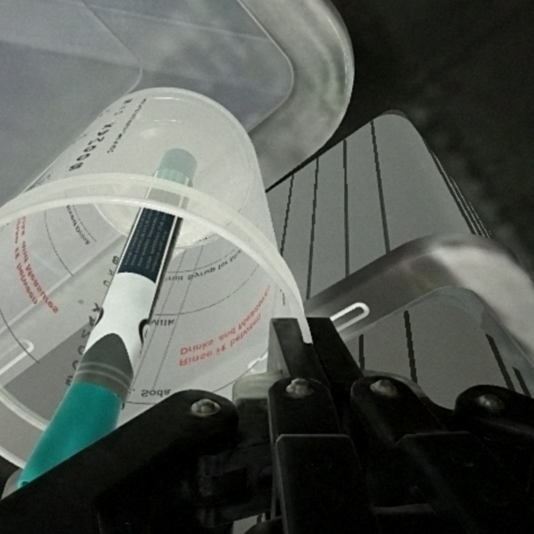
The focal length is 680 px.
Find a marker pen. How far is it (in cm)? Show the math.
Position in the image: (149, 252)
Edge pixels: (104, 298), (153, 314)
Size in the image = √((153 − 104)² + (314 − 298)²) = 52 px
Physical size ≈ 1.5 cm
Depth = focal length × physical size ÷ size in the image = 680 × 1.5 ÷ 52 = 19.6 cm
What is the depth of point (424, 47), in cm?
62.0
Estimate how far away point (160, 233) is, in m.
0.216
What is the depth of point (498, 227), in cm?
71.2
